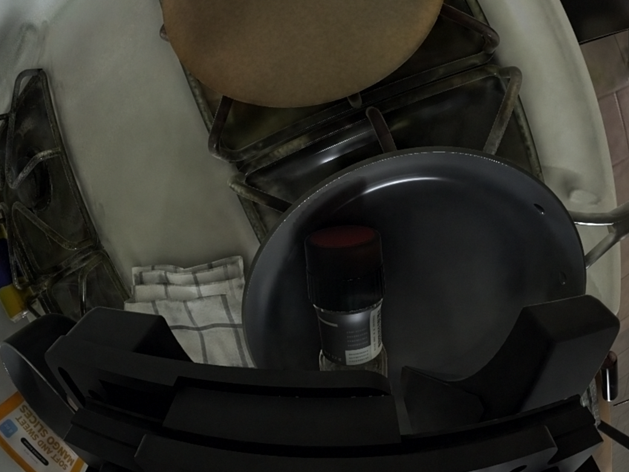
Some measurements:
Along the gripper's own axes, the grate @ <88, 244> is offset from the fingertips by 251 millimeters left, 15 millimeters up and 109 millimeters forward.
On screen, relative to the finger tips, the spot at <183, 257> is higher.
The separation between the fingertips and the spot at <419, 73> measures 189 millimeters.
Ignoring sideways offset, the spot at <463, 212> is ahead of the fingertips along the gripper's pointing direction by 61 millimeters.
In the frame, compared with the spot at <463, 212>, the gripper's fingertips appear lower.
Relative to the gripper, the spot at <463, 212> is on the right.
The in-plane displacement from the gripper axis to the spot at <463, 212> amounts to 72 millimeters right and 65 millimeters up.
